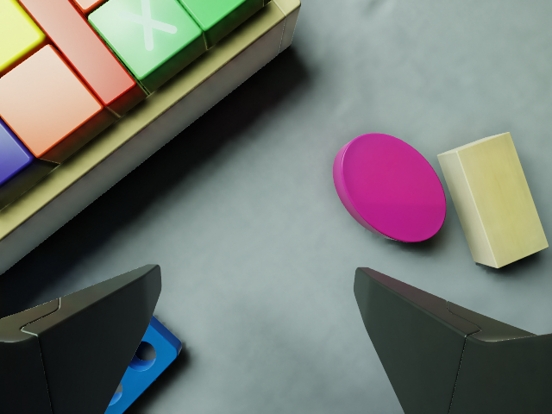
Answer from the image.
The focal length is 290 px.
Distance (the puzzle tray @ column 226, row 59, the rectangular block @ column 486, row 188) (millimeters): 131
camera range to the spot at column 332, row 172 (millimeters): 146
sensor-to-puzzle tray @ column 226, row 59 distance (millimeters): 112
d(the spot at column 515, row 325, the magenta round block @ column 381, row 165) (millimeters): 116
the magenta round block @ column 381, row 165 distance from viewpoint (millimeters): 133
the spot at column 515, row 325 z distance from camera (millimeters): 154
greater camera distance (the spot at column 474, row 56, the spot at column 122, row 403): spot at column 474, row 56
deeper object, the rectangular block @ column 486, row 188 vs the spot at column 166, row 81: rectangular block @ column 486, row 188
